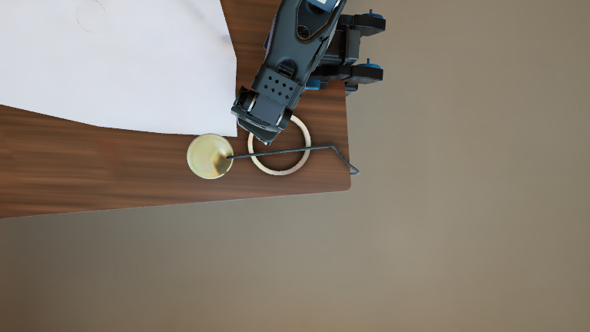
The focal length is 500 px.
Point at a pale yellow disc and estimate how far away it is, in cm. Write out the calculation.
Pixel: (215, 153)
Endpoints: (194, 139), (226, 172)
Span in pixels = sqrt((226 - 194)**2 + (172 - 139)**2) = 46 px
True span ~ 6.5 cm
Distance from the camera = focal length * true span / span in pixels = 500 * 6.5 / 46 = 70.7 cm
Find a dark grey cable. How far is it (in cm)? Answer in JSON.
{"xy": [323, 147], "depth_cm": 74.0}
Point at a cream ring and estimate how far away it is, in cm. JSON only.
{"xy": [280, 173], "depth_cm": 73.2}
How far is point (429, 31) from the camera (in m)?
1.578
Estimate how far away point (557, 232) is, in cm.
164.1
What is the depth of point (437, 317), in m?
1.573
